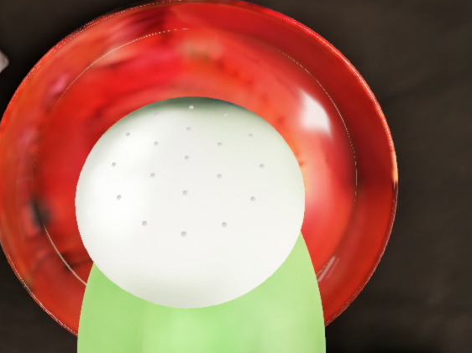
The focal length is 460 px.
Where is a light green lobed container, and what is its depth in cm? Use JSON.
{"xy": [165, 272], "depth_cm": 6.3}
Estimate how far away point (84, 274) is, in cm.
26.0
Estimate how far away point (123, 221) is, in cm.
6.4
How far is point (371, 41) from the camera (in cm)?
22.5
